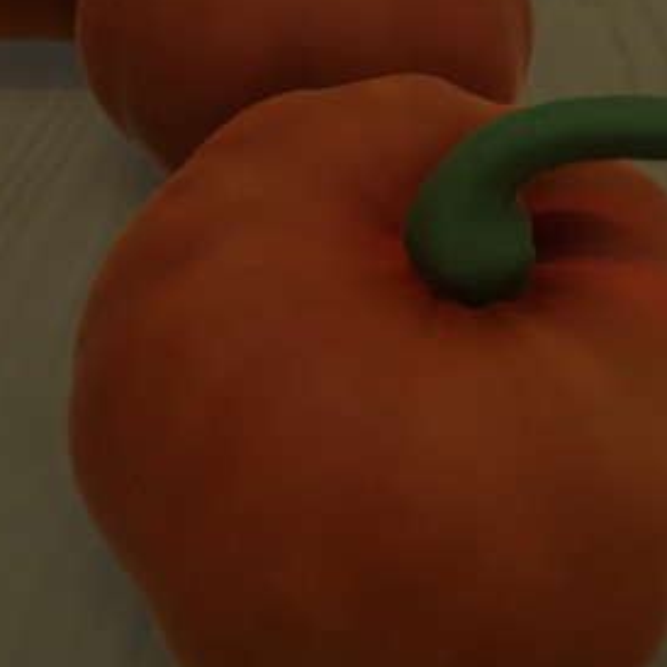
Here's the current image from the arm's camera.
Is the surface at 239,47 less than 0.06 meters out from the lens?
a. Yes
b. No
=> b. No
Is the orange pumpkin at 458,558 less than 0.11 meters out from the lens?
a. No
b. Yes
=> b. Yes
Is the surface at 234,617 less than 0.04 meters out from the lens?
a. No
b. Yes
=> a. No
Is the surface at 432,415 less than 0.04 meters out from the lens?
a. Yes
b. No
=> b. No
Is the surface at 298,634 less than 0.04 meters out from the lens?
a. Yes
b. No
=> b. No
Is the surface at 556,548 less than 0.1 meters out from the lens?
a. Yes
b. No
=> a. Yes
